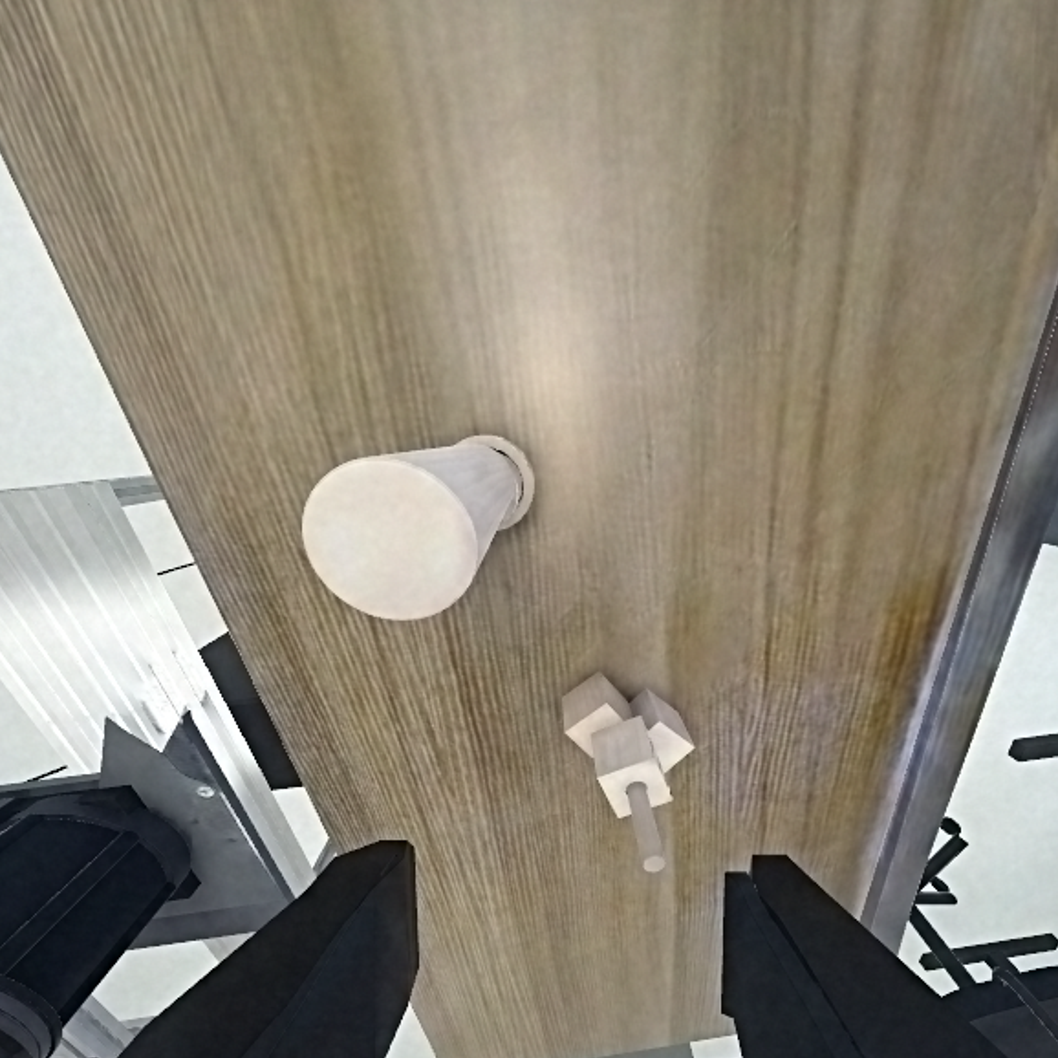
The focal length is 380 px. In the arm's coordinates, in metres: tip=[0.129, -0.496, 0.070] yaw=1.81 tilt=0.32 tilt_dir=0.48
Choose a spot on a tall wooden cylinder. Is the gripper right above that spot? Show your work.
Tall wooden cylinder: at (394, 555)
Spot straight below the gripper: (551, 585)
Gap right in the picture ≈ -0.029 m
Gap up in the picture ≈ 0.053 m
Picture right, in the arm's axes = (cos(yaw), sin(yaw)) = (cos(1.81), sin(1.81)) = (-0.237, 0.972)
Picture up, in the arm's axes = (-sin(yaw), cos(yaw)) = (-0.972, -0.237)
Move = gap right × picture right + gap up × picture up = -0.029 × (-0.237, 0.972) + 0.053 × (-0.972, -0.237) = (-0.045, -0.041) m
Target = tip + move = (0.129, -0.496) + (-0.045, -0.041) = (0.084, -0.537) m
Length of the move = √((-0.045)² + (-0.041)²) = 0.061 m
Lined up (within 0.02 m)? 0.061 ≥ 0.02, so no
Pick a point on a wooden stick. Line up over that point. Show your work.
Wooden stick: at (639, 793)
Spot straight below the gripper: (551, 585)
Gap right in the picture ≈ 0.037 m
Gap up in the picture ≈ -0.077 m
Picture right, in the arm's axes = (cos(yaw), sin(yaw)) = (cos(1.81), sin(1.81)) = (-0.237, 0.972)
Picture up, in the arm's axes = (-sin(yaw), cos(yaw)) = (-0.972, -0.237)
Move = gap right × picture right + gap up × picture up = 0.037 × (-0.237, 0.972) + (-0.077) × (-0.972, -0.237) = (0.066, 0.054) m
Target = tip + move = (0.129, -0.496) + (0.066, 0.054) = (0.195, -0.442) m
Length of the move = √(0.066² + 0.054²) = 0.085 m
Lined up already (within 0.02 m)? 0.085 ≥ 0.02, so no
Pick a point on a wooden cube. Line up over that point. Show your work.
Wooden cube: at (595, 701)
Spot straight below the gripper: (551, 585)
Gap right in the picture ≈ 0.022 m
Gap up in the picture ≈ -0.059 m
Picture right, in the arm's axes = (cos(yaw), sin(yaw)) = (cos(1.81), sin(1.81)) = (-0.237, 0.972)
Picture up, in the arm's axes = (-sin(yaw), cos(yaw)) = (-0.972, -0.237)
Move = gap right × picture right + gap up × picture up = 0.022 × (-0.237, 0.972) + (-0.059) × (-0.972, -0.237) = (0.052, 0.035) m
Target = tip + move = (0.129, -0.496) + (0.052, 0.035) = (0.181, -0.461) m
Length of the move = √(0.052² + 0.035²) = 0.063 m
Lined up already (within 0.02 m)? 0.063 ≥ 0.02, so no
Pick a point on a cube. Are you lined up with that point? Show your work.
Cube: at (639, 762)
Spot straight below the gripper: (551, 585)
Gap right in the picture ≈ 0.037 m
Gap up in the picture ≈ -0.066 m
Picture right, in the arm's axes = (cos(yaw), sin(yaw)) = (cos(1.81), sin(1.81)) = (-0.237, 0.972)
Picture up, in the arm's axes = (-sin(yaw), cos(yaw)) = (-0.972, -0.237)
Move = gap right × picture right + gap up × picture up = 0.037 × (-0.237, 0.972) + (-0.066) × (-0.972, -0.237) = (0.055, 0.052) m
Target = tip + move = (0.129, -0.496) + (0.055, 0.052) = (0.184, -0.444) m
Length of the move = √(0.055² + 0.052²) = 0.076 m
Lined up (within 0.02 m)? 0.076 ≥ 0.02, so no
